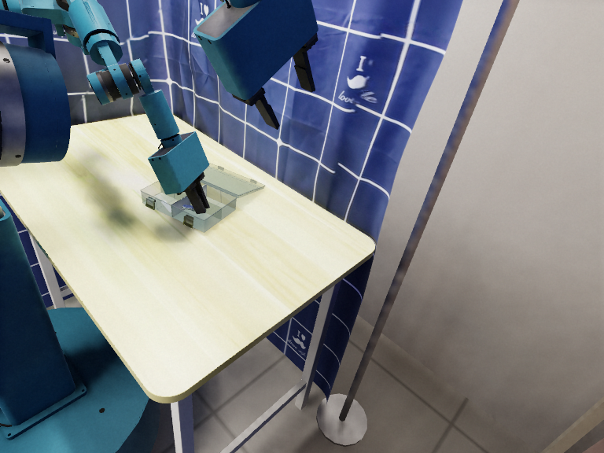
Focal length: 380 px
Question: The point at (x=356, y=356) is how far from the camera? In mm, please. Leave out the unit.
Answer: 1536

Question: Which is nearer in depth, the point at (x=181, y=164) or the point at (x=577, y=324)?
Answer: point at (x=181, y=164)

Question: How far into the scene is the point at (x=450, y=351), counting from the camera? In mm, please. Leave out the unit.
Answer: 1434

